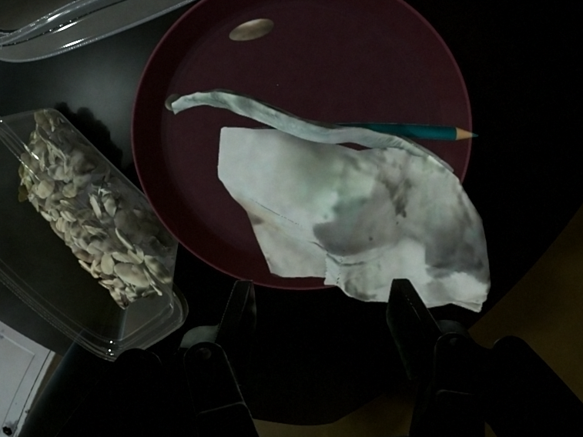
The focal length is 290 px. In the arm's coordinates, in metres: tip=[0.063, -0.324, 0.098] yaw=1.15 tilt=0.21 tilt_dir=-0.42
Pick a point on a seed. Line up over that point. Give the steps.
Seed: at (246, 29)
Going straight down, the gripper lands at: (315, 238)
Error right in the picture: about -0.035 m
Error up in the picture: about 0.105 m
Picture right, in the arm's axes = (cos(yaw), sin(yaw)) = (cos(1.15), sin(1.15)) = (0.408, 0.913)
Picture up, in the arm's axes = (-sin(yaw), cos(yaw)) = (-0.913, 0.408)
Move = error right * picture right + error up * picture up = -0.035 * (0.408, 0.913) + 0.105 * (-0.913, 0.408) = (-0.110, 0.011) m
New position = tip + move = (0.063, -0.324) + (-0.110, 0.011) = (-0.047, -0.313) m
Length of the move = sqrt((-0.110)^2 + 0.011^2) = 0.111 m
Already lined up (within 0.02 m)? 0.111 >= 0.02, so no
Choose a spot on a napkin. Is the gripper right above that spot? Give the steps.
Napkin: at (337, 188)
Going straight down, the gripper lands at: (315, 238)
Error right in the picture: about 0.009 m
Error up in the picture: about 0.032 m
Picture right, in the arm's axes = (cos(yaw), sin(yaw)) = (cos(1.15), sin(1.15)) = (0.408, 0.913)
Picture up, in the arm's axes = (-sin(yaw), cos(yaw)) = (-0.913, 0.408)
Move = error right * picture right + error up * picture up = 0.009 * (0.408, 0.913) + 0.032 * (-0.913, 0.408) = (-0.026, 0.021) m
New position = tip + move = (0.063, -0.324) + (-0.026, 0.021) = (0.037, -0.303) m
Length of the move = sqrt((-0.026)^2 + 0.021^2) = 0.033 m
Lined up (within 0.02 m)? 0.033 >= 0.02, so no
